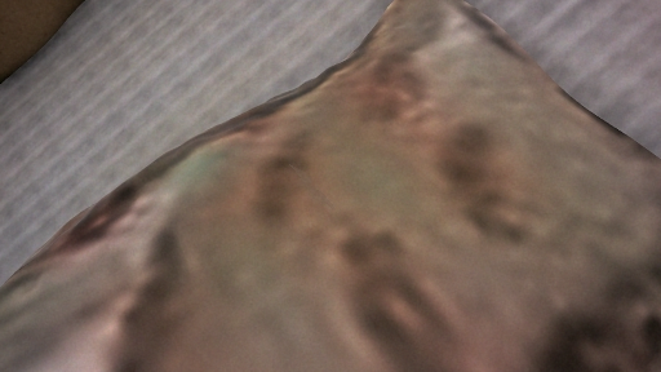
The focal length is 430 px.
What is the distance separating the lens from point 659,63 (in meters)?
0.095

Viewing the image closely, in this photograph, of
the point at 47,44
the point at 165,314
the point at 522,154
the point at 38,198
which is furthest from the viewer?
the point at 47,44

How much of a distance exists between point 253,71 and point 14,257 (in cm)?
9.0

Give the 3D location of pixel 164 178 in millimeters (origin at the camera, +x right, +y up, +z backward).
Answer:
(-29, 1, -75)

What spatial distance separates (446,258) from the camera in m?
0.063

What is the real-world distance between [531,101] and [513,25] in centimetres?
3.3

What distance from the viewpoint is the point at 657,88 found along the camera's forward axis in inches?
3.70

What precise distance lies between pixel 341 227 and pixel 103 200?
1.80 inches

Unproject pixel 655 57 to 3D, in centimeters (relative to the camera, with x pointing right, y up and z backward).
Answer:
(7.3, 2.9, -9.6)

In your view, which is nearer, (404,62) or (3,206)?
(404,62)

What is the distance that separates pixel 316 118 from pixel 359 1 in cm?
5.6

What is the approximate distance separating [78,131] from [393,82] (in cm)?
10.6

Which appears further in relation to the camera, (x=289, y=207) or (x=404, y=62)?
(x=404, y=62)

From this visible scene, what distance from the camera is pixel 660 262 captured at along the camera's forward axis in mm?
69

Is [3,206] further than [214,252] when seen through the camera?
Yes

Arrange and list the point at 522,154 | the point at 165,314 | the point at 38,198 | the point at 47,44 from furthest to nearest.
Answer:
1. the point at 47,44
2. the point at 38,198
3. the point at 522,154
4. the point at 165,314

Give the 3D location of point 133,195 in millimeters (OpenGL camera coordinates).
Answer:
(-34, -2, -74)

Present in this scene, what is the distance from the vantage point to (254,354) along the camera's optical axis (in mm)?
51

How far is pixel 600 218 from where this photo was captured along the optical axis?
7.2 cm

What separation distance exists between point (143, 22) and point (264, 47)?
48 millimetres

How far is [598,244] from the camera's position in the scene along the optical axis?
0.070 metres

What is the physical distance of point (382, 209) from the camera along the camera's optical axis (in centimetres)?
6.7

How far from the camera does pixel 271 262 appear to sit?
0.058 metres
